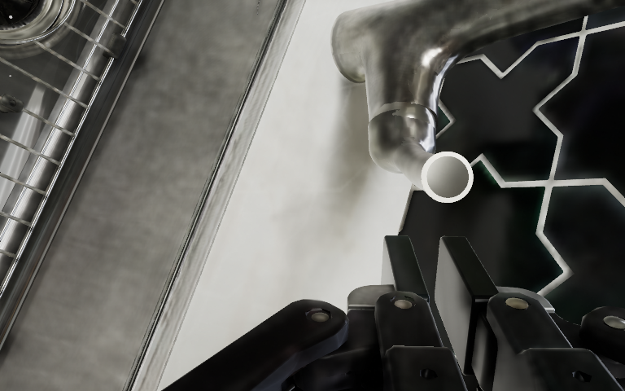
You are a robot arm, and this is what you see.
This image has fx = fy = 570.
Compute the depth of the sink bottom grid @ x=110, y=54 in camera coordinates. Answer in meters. 0.500 m
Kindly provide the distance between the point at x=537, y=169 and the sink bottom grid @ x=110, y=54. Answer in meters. 0.363 m
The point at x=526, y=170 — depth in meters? 0.354 m
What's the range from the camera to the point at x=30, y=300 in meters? 0.435 m
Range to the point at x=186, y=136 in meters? 0.378 m
